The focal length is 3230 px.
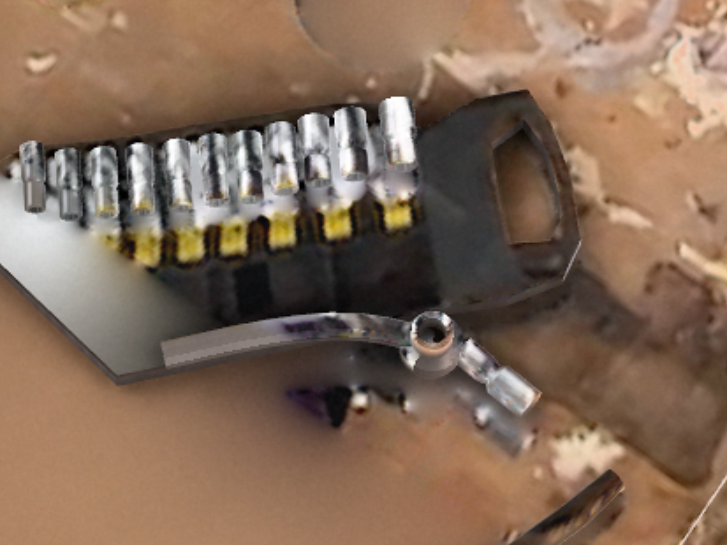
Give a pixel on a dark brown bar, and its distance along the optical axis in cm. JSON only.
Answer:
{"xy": [604, 491], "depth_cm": 149.7}

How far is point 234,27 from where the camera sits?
159.5 centimetres

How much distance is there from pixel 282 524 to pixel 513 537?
0.107 metres

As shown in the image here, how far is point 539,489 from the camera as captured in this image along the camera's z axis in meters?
1.509

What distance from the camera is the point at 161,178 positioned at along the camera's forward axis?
5.085 feet

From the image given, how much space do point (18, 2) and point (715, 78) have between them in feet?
1.134

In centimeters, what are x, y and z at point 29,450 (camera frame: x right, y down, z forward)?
(-15.6, 8.4, 150.9)

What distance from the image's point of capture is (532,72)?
1591 millimetres

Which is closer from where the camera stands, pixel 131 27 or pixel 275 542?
pixel 275 542

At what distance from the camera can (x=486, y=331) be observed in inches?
60.57

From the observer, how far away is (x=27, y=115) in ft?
5.165

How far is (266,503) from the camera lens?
4.931 feet

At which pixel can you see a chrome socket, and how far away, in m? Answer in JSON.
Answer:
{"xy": [279, 148], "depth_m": 1.542}

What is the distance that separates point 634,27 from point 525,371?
19.1 cm

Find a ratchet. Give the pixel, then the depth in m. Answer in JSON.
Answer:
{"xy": [430, 343], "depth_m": 1.512}

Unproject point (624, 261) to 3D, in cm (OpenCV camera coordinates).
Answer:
(12.5, -0.5, 155.4)

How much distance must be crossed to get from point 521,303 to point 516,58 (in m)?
0.130

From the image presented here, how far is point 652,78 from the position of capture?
1.591m
